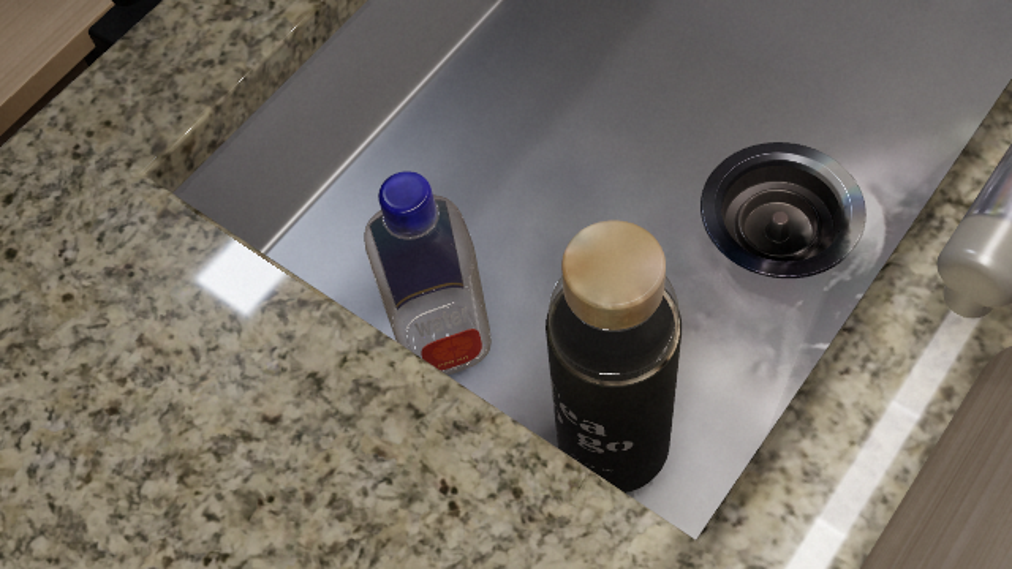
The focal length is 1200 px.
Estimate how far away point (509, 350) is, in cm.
81.7
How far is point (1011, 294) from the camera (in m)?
0.529
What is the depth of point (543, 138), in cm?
90.4
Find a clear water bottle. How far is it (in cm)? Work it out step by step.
Location: (448, 305)
Opposite edges: (382, 303), (478, 271)
Span in pixels = √((478 - 382)² + (303 - 271)²) = 101 px
True span ≈ 6.1 cm
Distance = focal length × true span / span in pixels = 1200 × 6.1 / 101 = 72.5 cm
